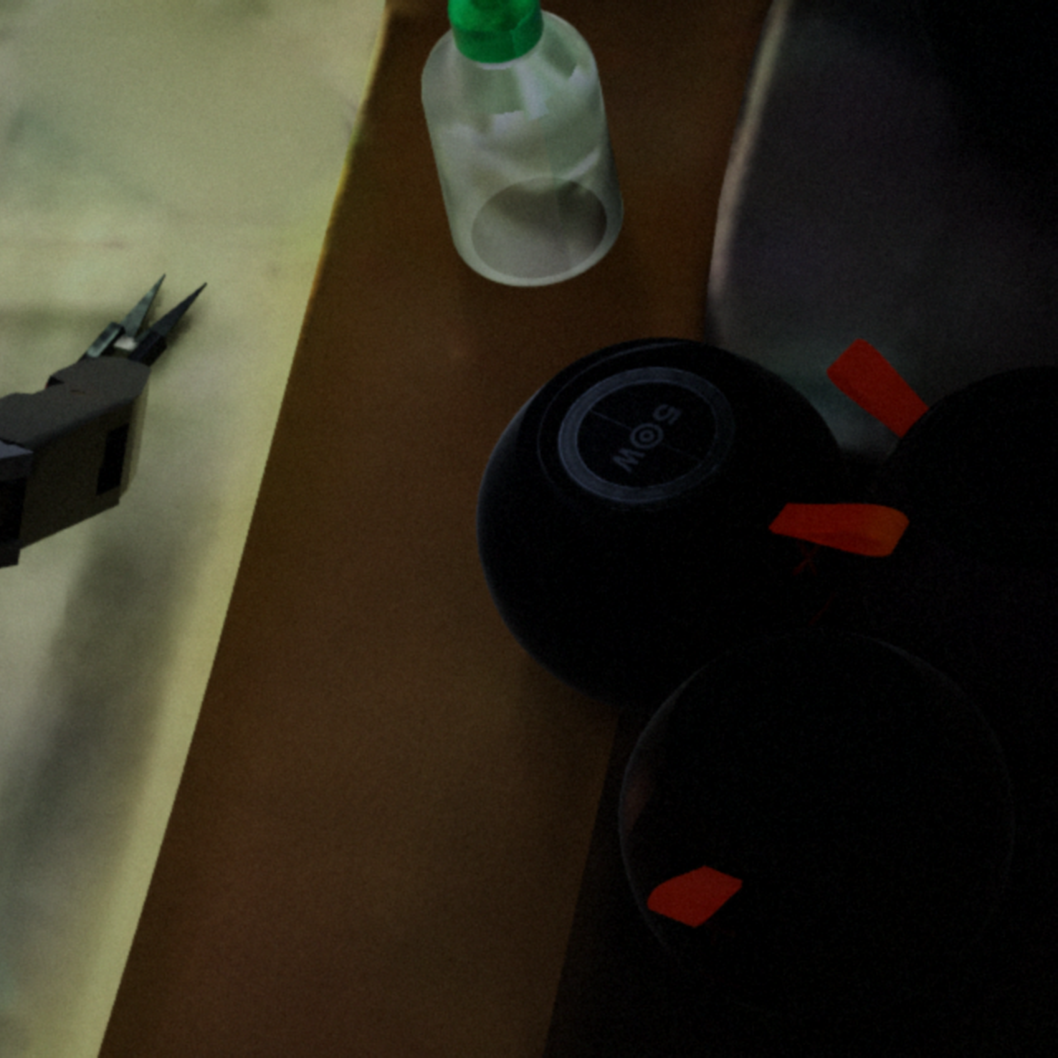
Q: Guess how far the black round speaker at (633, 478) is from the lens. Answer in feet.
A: ~7.6 ft
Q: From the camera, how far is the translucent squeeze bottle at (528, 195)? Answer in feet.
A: ~8.1 ft
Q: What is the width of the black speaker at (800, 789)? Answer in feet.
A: ~0.4 ft
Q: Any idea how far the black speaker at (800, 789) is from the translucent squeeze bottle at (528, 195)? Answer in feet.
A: ~1.1 ft
